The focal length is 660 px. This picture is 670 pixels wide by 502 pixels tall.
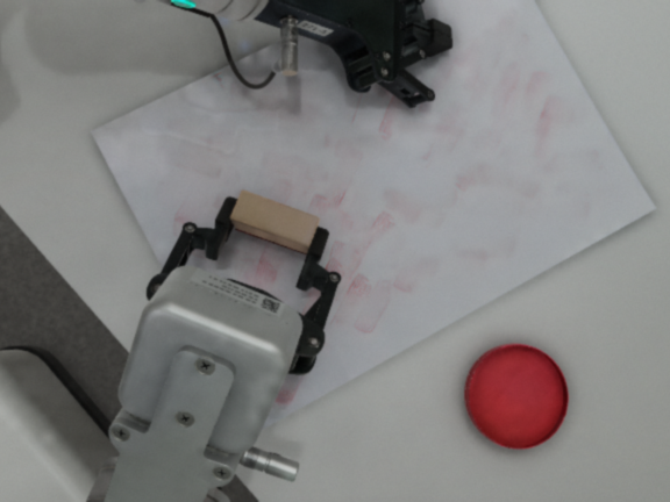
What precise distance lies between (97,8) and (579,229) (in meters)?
0.34

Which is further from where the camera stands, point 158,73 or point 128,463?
point 158,73

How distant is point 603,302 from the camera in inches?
16.76

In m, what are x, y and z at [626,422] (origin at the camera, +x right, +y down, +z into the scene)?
(0.185, 0.109, 0.418)

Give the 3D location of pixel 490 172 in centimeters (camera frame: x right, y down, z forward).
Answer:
(10.0, -5.1, 42.7)

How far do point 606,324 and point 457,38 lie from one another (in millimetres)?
210

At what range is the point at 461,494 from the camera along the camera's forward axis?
40.4 cm

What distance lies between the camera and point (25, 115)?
40.9 cm

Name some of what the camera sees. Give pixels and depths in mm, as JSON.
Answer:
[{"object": "tan rectangular block", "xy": [287, 226], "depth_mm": 356}]

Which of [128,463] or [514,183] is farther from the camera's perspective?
[514,183]

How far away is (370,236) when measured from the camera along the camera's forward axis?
1.365ft

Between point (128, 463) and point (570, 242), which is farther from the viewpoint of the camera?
point (570, 242)

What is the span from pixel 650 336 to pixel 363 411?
0.632 feet

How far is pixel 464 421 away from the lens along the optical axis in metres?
0.41

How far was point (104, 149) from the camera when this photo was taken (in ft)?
1.34

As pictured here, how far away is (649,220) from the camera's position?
435 millimetres

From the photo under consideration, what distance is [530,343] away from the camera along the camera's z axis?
41.9 cm

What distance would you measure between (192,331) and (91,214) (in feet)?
0.85
